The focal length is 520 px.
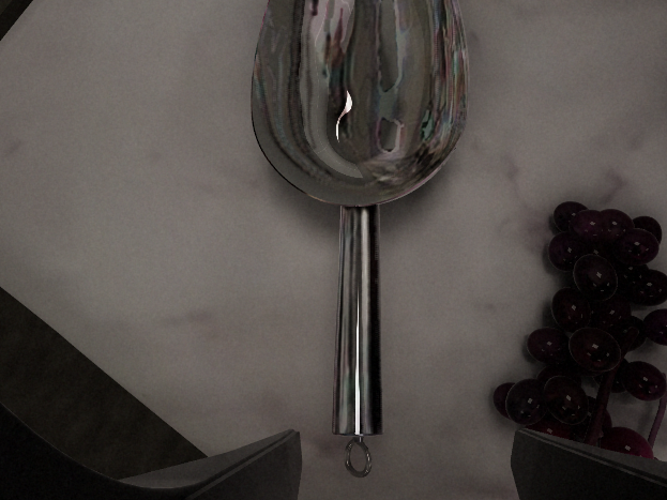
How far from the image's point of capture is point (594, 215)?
0.247 m

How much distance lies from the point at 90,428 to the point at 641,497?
1.142 metres

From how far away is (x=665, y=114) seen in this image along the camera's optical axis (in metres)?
0.269

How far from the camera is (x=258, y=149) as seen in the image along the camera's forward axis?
0.972 ft

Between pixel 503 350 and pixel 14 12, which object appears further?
pixel 14 12

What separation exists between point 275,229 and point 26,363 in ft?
3.243

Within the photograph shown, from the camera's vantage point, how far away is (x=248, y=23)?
0.303m

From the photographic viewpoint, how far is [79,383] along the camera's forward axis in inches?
41.62

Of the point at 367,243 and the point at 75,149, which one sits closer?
the point at 367,243

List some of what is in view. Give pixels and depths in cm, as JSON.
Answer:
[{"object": "silver metal scoop", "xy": [384, 118], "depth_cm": 28.7}]

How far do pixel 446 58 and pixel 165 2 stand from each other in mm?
171

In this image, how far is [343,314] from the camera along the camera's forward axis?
21.7cm

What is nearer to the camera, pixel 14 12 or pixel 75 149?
pixel 75 149

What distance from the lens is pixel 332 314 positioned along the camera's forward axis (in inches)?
11.18

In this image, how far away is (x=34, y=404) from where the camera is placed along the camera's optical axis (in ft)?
3.495

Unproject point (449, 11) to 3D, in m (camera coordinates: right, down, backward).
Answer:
(0.059, -0.122, -0.256)

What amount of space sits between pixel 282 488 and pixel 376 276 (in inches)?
4.93

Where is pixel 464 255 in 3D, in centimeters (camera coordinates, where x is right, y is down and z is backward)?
(7.1, 0.3, -27.7)
